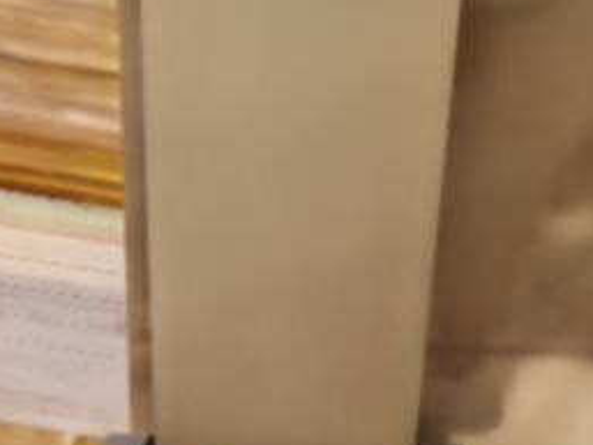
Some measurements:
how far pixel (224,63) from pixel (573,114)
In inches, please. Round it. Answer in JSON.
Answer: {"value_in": 2}
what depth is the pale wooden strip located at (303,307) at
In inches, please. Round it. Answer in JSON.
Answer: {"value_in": 5}
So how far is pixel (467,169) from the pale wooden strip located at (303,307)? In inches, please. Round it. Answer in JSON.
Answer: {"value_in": 1}
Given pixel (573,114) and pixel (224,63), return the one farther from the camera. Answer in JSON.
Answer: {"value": "pixel (573,114)"}
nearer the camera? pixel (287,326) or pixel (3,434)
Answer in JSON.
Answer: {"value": "pixel (287,326)"}
